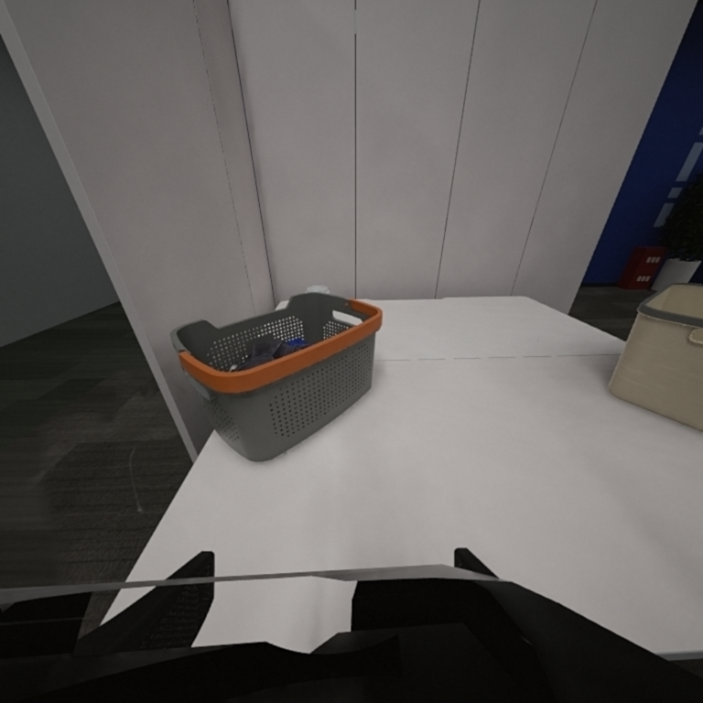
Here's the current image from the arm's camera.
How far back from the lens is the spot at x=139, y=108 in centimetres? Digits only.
46.5
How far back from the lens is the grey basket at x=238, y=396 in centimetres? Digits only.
36.7
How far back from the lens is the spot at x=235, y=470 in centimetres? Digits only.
43.5
